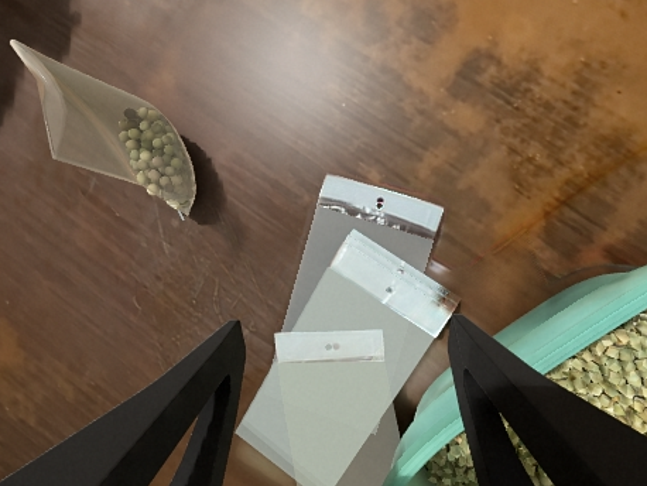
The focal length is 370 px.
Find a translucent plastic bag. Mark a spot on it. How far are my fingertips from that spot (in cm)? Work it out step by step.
Where the fingertips would meet: at (346, 333), depth ≈ 11.0 cm
Translucent plastic bag: at (322, 414), depth ≈ 27.3 cm
Ahead = object depth - fingertip depth = 27.3 - 11.0 = 16.3 cm
Right of the fingertips ≈ -1.7 cm
Down from the fingertips ≈ 11.0 cm
Distance = sqrt(ahead^2 + right^2 + down^2) = sqrt(16.3^2 + (-1.7)^2 + 11.0^2) = 19.7 cm
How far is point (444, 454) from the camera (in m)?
0.244
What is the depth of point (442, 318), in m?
0.261
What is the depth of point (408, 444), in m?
0.191
